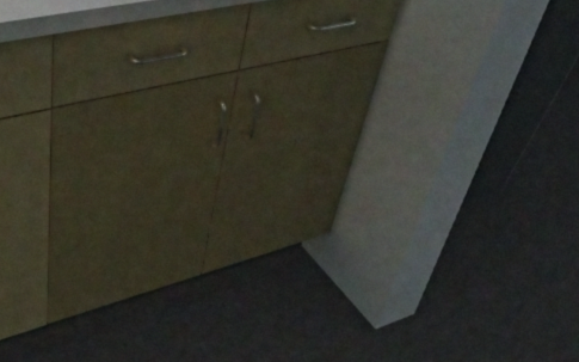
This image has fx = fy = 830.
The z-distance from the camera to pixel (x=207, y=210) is 1.75 metres.
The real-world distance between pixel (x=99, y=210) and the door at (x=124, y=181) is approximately 0.08 metres.
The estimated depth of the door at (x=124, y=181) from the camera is 1.55 metres.
